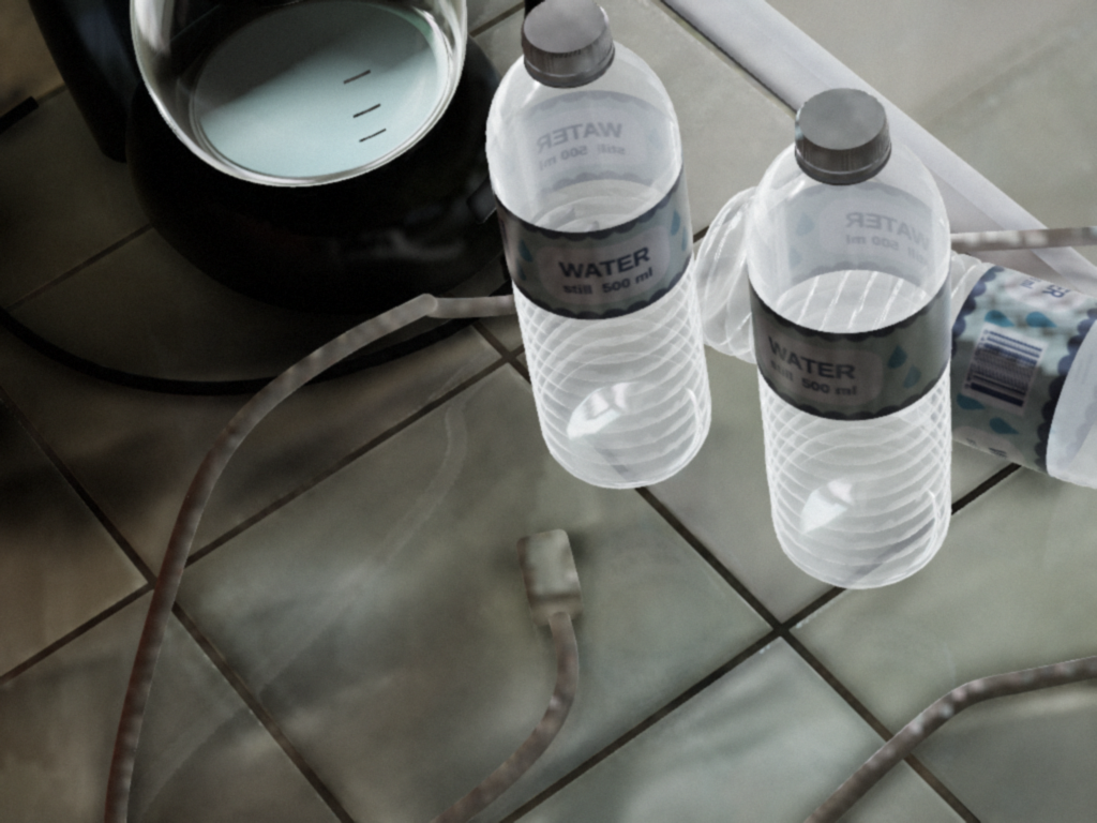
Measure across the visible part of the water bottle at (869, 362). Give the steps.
Physical size ≈ 5.9 cm
Endpoints: (757, 370), (950, 357)
Size in the image = √((950 - 757)² + (370 - 357)²) = 193 px
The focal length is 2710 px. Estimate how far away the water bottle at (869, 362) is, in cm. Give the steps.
Distance from the camera = focal length · physical size / size in the image = 2710 · 5.9 / 193 = 82.8 cm
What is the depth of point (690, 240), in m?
0.879
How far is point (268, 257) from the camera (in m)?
1.003
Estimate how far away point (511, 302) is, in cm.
99.3
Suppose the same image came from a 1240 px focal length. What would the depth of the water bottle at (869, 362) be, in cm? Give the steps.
Distance from the camera = focal length · physical size / size in the image = 1240 · 5.9 / 193 = 37.9 cm
